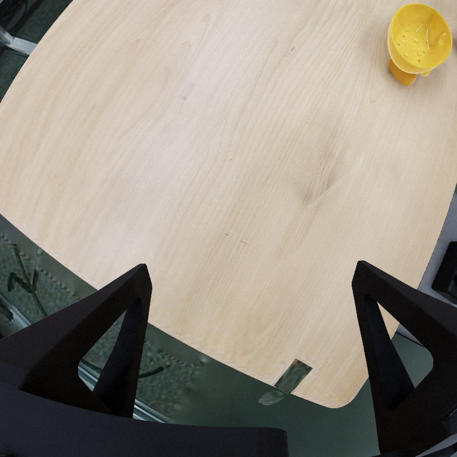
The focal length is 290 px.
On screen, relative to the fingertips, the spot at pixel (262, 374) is lower.
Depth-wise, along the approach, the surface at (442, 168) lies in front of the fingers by 7.0 in.
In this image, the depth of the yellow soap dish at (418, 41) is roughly 10.0 in.
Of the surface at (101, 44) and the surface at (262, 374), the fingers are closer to the surface at (262, 374).
